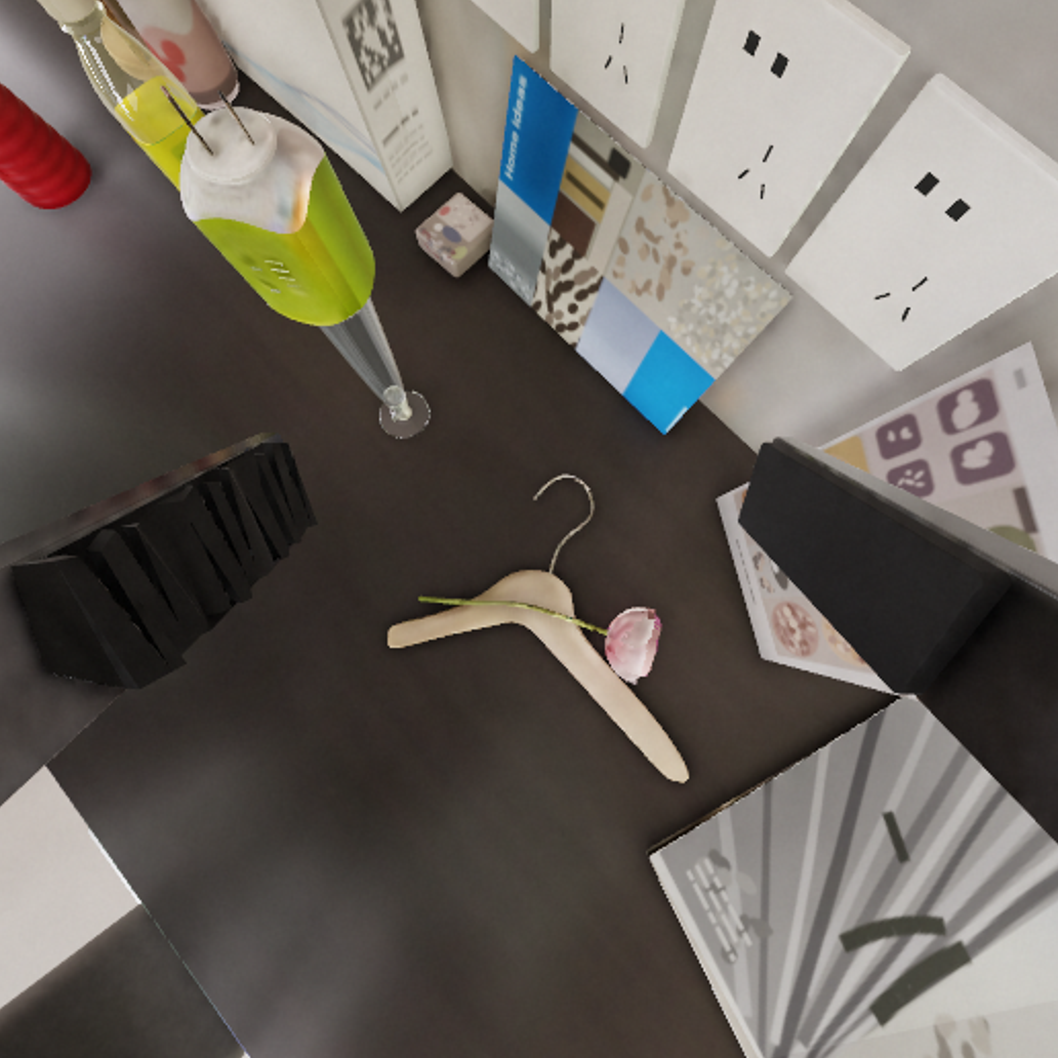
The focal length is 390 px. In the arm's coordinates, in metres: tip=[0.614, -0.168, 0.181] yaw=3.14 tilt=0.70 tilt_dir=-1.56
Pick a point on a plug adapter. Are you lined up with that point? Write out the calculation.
Plug adapter: at (294, 204)
Where the gripper would land if lowered straight down: (537, 570)
Error right in the picture ≈ -0.100 m
Error up in the picture ≈ 0.136 m
Picture right, in the arm's axes = (cos(yaw), sin(yaw)) = (cos(3.14), sin(3.14)) = (-1.000, 0.002)
Picture up, in the arm's axes = (-sin(yaw), cos(yaw)) = (-0.002, -1.000)
Move = error right × picture right + error up × picture up = -0.100 × (-1.000, 0.002) + 0.136 × (-0.002, -1.000) = (0.100, -0.136) m
Target = tip + move = (0.614, -0.168) + (0.100, -0.136) = (0.714, -0.304) m
Length of the move = √(0.100² + (-0.136)²) = 0.169 m
Lined up (within 0.02 m)? 0.169 ≥ 0.02, so no
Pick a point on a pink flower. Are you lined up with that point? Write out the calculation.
Pink flower: at (636, 628)
Where the gripper would land if lowered straight down: (537, 570)
Error right in the picture ≈ 0.072 m
Error up in the picture ≈ -0.045 m
Picture right, in the arm's axes = (cos(yaw), sin(yaw)) = (cos(3.14), sin(3.14)) = (-1.000, 0.002)
Picture up, in the arm's axes = (-sin(yaw), cos(yaw)) = (-0.002, -1.000)
Move = error right × picture right + error up × picture up = 0.072 × (-1.000, 0.002) + (-0.045) × (-0.002, -1.000) = (-0.072, 0.045) m
Target = tip + move = (0.614, -0.168) + (-0.072, 0.045) = (0.542, -0.123) m
Length of the move = √((-0.072)² + 0.045²) = 0.085 m
Lined up (within 0.02 m)? 0.085 ≥ 0.02, so no
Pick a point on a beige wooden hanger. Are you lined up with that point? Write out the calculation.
Beige wooden hanger: at (599, 683)
Where the gripper would land if lowered straight down: (537, 570)
Error right in the picture ≈ 0.051 m
Error up in the picture ≈ -0.093 m
Picture right, in the arm's axes = (cos(yaw), sin(yaw)) = (cos(3.14), sin(3.14)) = (-1.000, 0.002)
Picture up, in the arm's axes = (-sin(yaw), cos(yaw)) = (-0.002, -1.000)
Move = error right × picture right + error up × picture up = 0.051 × (-1.000, 0.002) + (-0.093) × (-0.002, -1.000) = (-0.051, 0.093) m
Target = tip + move = (0.614, -0.168) + (-0.051, 0.093) = (0.563, -0.075) m
Length of the move = √((-0.051)² + 0.093²) = 0.106 m
Lined up (within 0.02 m)? 0.106 ≥ 0.02, so no
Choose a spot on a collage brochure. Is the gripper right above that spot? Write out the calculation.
Collage brochure: at (612, 214)
Where the gripper would land if lowered straight down: (537, 570)
Error right in the picture ≈ 0.052 m
Error up in the picture ≈ 0.244 m
Picture right, in the arm's axes = (cos(yaw), sin(yaw)) = (cos(3.14), sin(3.14)) = (-1.000, 0.002)
Picture up, in the arm's axes = (-sin(yaw), cos(yaw)) = (-0.002, -1.000)
Move = error right × picture right + error up × picture up = 0.052 × (-1.000, 0.002) + 0.244 × (-0.002, -1.000) = (-0.052, -0.244) m
Target = tip + move = (0.614, -0.168) + (-0.052, -0.244) = (0.562, -0.412) m
Length of the move = √((-0.052)² + (-0.244)²) = 0.249 m
Lined up (within 0.02 m)? 0.249 ≥ 0.02, so no
